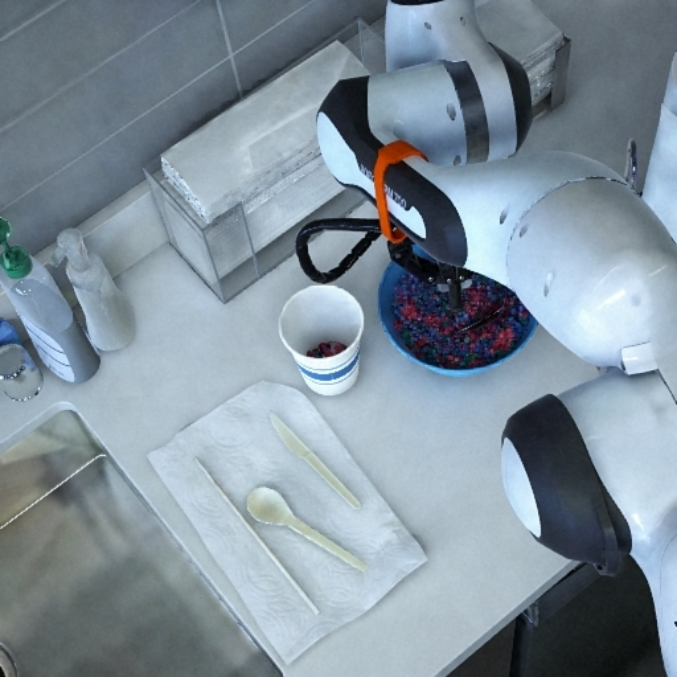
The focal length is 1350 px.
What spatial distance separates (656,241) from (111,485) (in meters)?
0.93

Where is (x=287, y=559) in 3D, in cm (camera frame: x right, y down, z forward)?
(-5.2, 22.8, 139.2)

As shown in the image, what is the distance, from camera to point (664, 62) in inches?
64.80

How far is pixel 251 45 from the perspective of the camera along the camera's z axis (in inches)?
57.51

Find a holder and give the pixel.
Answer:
(550, 102)

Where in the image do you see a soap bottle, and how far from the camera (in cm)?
(77, 347), 143.4 cm

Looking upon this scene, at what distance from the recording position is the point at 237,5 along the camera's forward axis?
4.588 ft

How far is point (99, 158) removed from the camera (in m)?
1.43

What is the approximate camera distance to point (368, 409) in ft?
4.81

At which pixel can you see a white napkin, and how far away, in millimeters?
(382, 536), 1392 millimeters

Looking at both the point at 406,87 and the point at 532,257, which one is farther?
the point at 406,87

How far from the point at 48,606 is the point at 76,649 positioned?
0.06 meters

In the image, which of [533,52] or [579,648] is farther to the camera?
[579,648]

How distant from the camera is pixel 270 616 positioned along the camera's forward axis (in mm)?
1366

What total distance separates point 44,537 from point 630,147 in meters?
0.81

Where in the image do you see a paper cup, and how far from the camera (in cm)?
(304,315), 144.1 cm

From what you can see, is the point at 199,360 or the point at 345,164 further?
the point at 199,360

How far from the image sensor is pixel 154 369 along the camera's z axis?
4.952 ft

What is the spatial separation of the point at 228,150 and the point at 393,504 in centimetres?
40.7

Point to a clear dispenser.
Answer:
(218, 259)

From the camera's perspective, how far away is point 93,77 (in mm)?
1332

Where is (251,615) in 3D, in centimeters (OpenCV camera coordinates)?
(-8.8, 28.1, 137.0)

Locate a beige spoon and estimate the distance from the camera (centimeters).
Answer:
(261, 504), 141.8 centimeters
